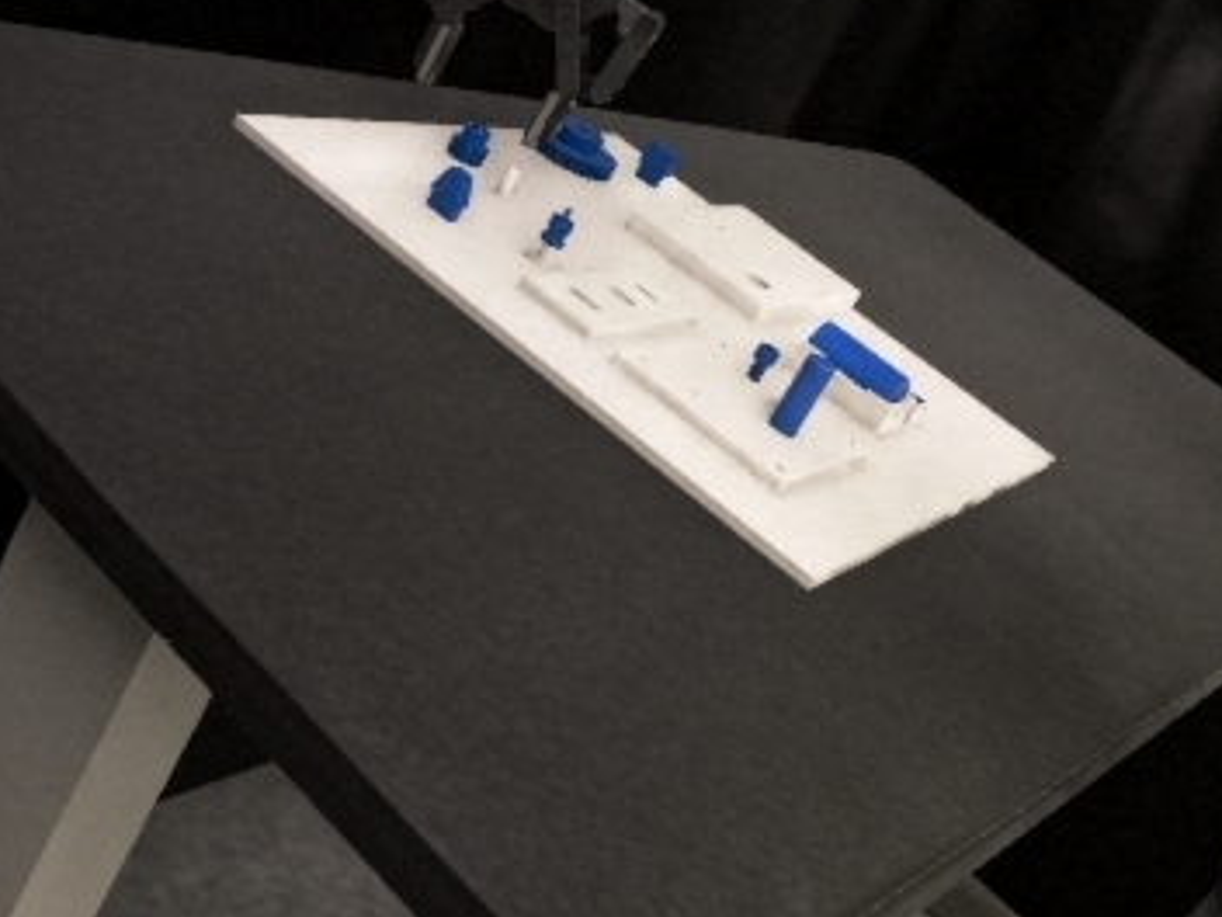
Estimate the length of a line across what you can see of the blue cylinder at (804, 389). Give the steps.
Actual size ~ 4.5 cm
Edges: (778, 433), (824, 358)
Apparent size = sqrt((824 - 778)**2 + (433 - 358)**2) = 88 px
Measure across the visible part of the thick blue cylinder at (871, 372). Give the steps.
Actual size ~ 6.3 cm
Edges: (816, 331), (905, 398)
Apparent size = sqrt((905 - 816)**2 + (398 - 331)**2) = 111 px
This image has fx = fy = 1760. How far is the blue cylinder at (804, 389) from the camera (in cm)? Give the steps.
Depth = focal length * actual size / apparent size = 1760 * 4.5 / 88 = 90.0 cm
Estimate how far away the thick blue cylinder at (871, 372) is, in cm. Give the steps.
Depth = focal length * actual size / apparent size = 1760 * 6.3 / 111 = 99.9 cm
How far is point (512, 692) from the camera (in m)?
0.59
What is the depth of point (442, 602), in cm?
61.6
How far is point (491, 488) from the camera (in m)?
0.71
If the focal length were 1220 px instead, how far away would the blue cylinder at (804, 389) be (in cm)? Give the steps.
Depth = focal length * actual size / apparent size = 1220 * 4.5 / 88 = 62.4 cm
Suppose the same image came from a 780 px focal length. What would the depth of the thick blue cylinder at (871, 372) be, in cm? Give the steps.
Depth = focal length * actual size / apparent size = 780 * 6.3 / 111 = 44.3 cm
